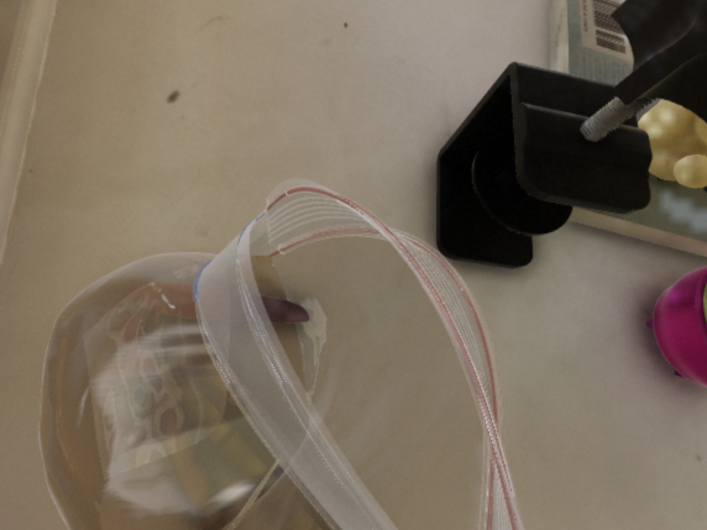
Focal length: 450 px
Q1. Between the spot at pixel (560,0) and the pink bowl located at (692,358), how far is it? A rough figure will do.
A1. 0.21 m

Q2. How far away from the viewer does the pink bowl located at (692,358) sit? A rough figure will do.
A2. 0.20 m

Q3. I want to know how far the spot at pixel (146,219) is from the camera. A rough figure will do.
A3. 0.18 m

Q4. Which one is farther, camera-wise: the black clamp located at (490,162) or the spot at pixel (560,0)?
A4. the spot at pixel (560,0)

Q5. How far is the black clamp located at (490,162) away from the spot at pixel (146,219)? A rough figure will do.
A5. 0.14 m

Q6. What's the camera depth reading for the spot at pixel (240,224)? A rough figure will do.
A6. 0.19 m

